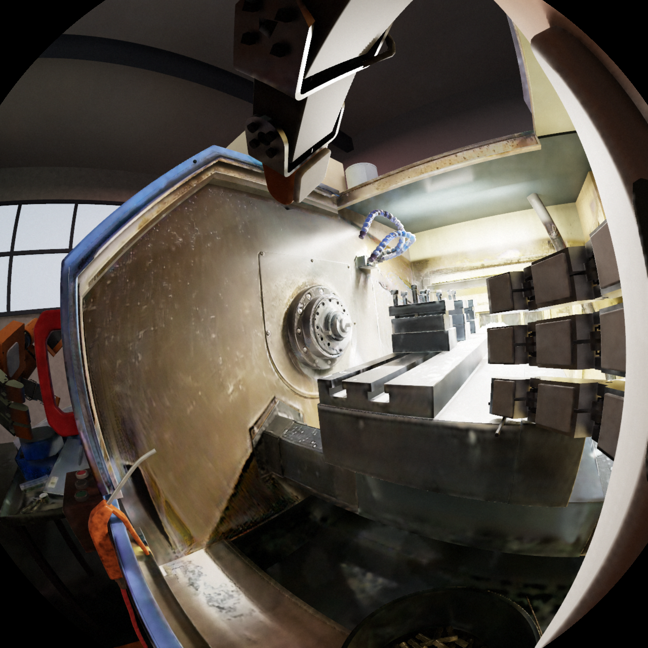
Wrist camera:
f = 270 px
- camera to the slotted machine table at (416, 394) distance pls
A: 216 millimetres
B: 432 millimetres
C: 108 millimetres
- A
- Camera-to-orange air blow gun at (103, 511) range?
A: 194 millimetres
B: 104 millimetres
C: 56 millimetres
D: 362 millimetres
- A
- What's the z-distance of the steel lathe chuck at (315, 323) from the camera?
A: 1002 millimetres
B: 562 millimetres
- B
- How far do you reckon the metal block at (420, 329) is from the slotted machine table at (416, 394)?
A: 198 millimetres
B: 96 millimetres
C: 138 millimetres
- A
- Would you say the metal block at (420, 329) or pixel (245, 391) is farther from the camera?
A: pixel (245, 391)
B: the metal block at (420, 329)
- A
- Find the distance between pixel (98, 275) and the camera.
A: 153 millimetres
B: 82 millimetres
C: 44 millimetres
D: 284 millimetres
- D
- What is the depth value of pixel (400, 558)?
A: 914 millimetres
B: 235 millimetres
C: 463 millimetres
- C
